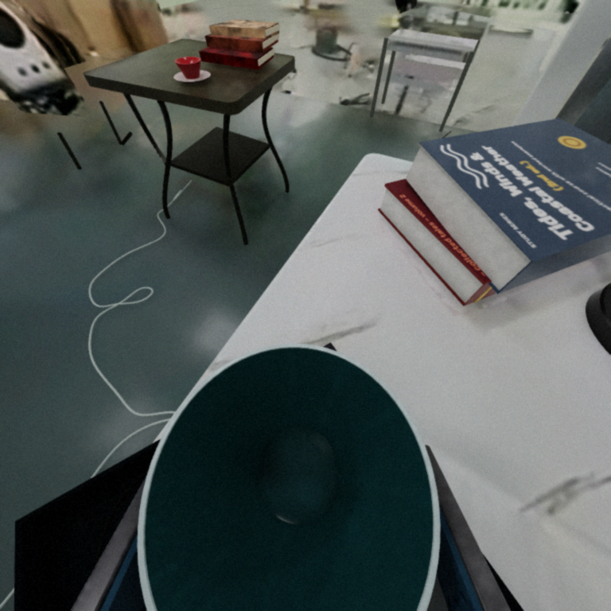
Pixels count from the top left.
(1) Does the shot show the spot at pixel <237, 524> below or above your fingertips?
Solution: below
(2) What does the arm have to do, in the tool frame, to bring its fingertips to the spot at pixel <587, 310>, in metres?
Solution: 0.309 to the right, then 0.017 down, then 0.172 forward
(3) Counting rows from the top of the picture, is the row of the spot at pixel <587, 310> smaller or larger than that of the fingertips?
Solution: smaller
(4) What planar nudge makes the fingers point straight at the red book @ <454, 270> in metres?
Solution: 0.168 to the right, then 0.021 up
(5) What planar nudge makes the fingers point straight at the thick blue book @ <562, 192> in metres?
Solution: 0.267 to the right, then 0.097 up
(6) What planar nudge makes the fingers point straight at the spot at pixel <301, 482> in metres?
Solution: 0.001 to the right, then 0.077 down
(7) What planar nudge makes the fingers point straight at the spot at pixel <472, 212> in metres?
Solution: 0.173 to the right, then 0.079 up
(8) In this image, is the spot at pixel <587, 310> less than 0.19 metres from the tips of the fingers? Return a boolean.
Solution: false
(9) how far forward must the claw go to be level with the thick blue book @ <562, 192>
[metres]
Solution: 0.213
